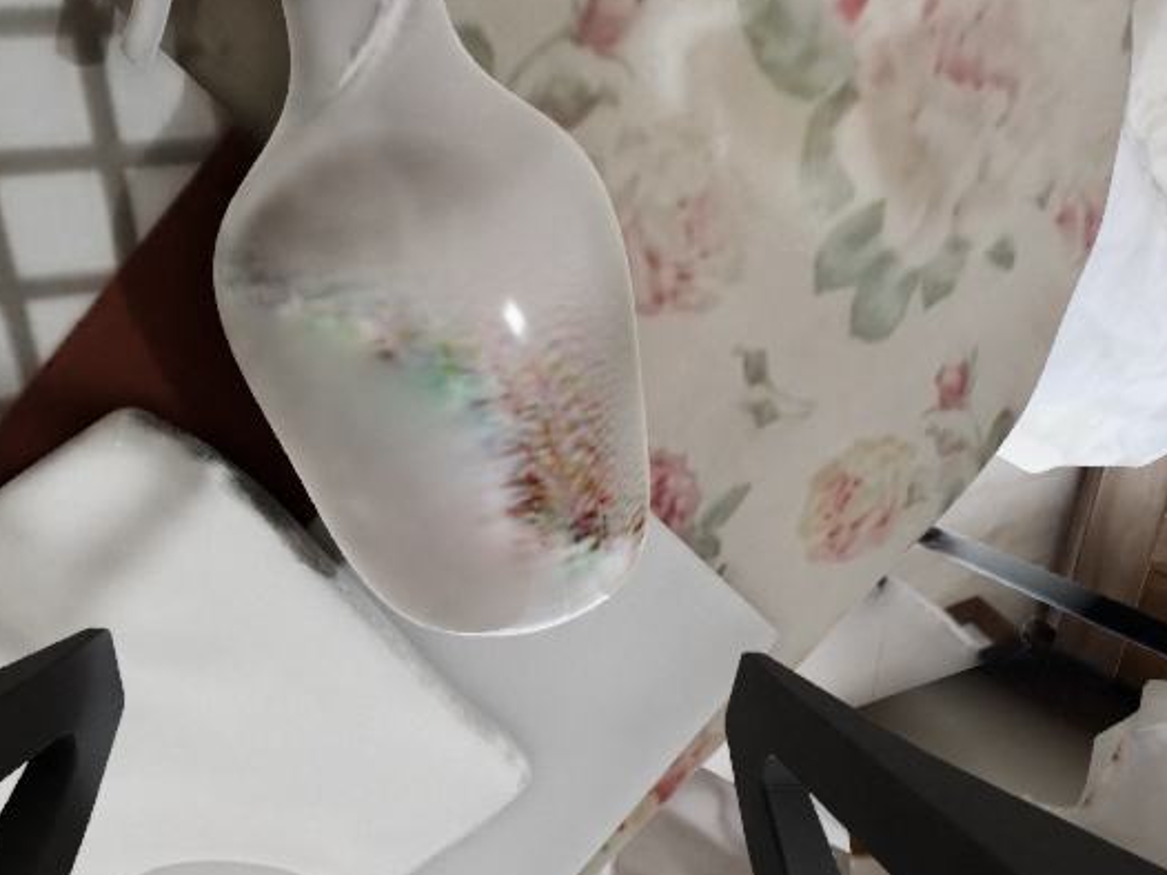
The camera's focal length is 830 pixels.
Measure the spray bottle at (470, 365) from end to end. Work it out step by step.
Real size ≈ 13.3 cm
Opposite edges: (288, 35), (601, 601)
Size in the image = sqrt((601 - 288)^2 + (601 - 35)^2) = 647 px
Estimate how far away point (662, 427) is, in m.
0.278
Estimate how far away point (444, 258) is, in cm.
14.7
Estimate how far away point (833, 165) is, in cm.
26.6
